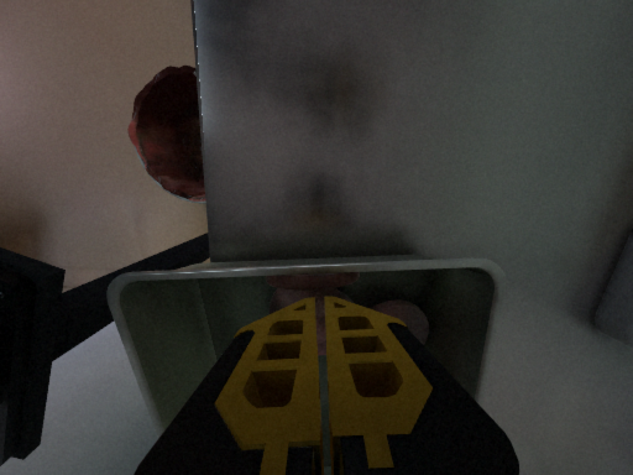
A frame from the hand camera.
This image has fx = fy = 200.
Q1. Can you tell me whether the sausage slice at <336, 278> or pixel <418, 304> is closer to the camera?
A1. The sausage slice at <336, 278>.

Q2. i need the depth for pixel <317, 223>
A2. About 5.9 inches.

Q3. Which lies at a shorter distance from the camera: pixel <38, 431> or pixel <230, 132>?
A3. Pixel <230, 132>.

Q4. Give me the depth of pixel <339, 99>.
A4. About 5.1 inches.

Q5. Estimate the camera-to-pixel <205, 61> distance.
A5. About 4.9 inches.

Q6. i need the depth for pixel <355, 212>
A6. About 5.8 inches.

